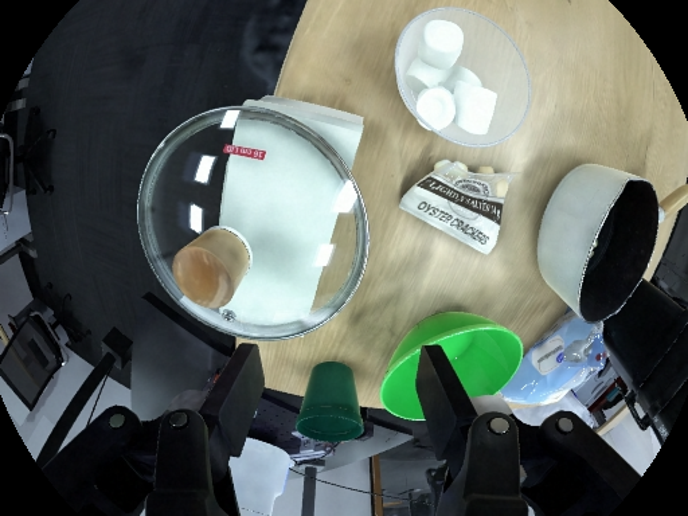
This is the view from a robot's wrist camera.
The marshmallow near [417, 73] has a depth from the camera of 13.8 cm.
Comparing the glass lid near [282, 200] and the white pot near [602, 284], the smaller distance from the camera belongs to the glass lid.
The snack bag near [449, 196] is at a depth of 18.2 cm.
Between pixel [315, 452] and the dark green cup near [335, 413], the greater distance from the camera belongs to pixel [315, 452].
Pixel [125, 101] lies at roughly 71.1 cm from the camera.
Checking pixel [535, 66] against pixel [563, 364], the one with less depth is pixel [535, 66].
